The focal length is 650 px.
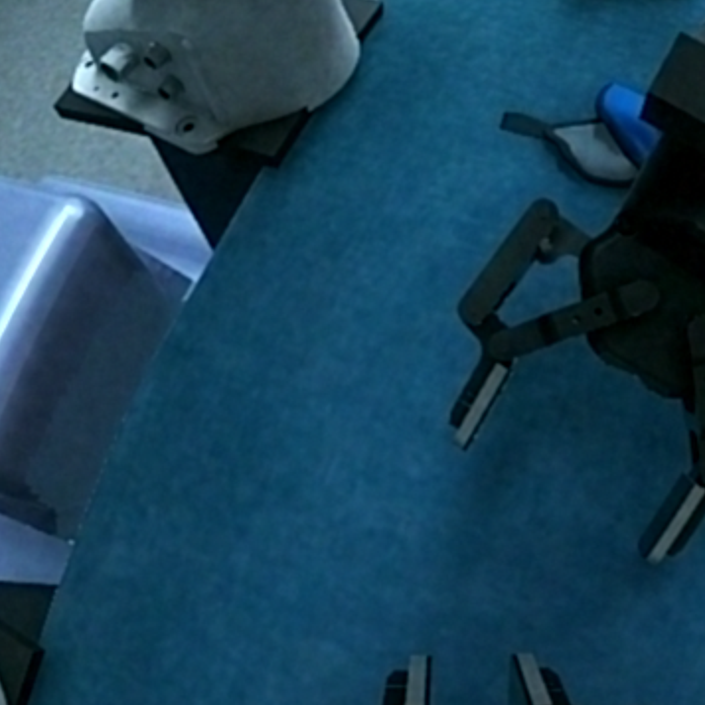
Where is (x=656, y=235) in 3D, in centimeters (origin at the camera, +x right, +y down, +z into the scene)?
(11.4, -4.7, 22.5)

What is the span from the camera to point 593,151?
0.385 metres

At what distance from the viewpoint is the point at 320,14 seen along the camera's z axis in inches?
14.76

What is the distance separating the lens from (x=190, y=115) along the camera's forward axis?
1.373 feet

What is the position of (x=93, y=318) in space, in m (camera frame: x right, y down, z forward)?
(-0.181, -0.026, 0.427)

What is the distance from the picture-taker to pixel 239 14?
13.42 inches

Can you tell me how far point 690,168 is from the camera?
20.5 centimetres

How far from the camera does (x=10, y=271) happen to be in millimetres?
375

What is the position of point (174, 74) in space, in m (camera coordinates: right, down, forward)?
(-0.119, -0.184, 0.390)

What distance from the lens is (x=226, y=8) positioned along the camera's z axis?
0.335 metres

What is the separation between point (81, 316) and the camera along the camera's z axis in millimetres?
413

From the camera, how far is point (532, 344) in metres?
0.242
